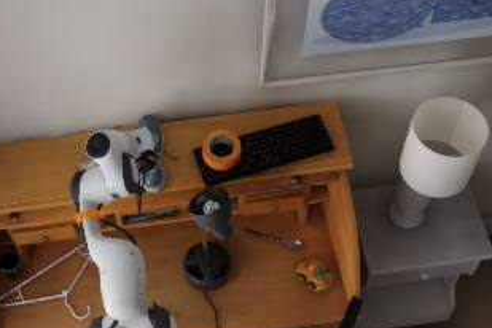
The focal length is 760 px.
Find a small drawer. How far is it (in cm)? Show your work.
Location: (295, 198)
Opposite edges: (243, 207), (302, 200)
Apparent size = √((302 − 243)² + (207 − 200)²) = 59 px
True size ≈ 19.8 cm
Depth = focal length × true size ÷ apparent size = 760 × 19.8 ÷ 59 = 255.1 cm
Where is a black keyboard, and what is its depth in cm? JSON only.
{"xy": [314, 144], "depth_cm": 241.6}
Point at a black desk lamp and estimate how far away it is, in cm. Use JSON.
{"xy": [214, 214], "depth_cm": 219.1}
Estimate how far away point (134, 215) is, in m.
2.603
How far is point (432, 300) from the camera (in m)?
3.235
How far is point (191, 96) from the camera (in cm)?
242.7
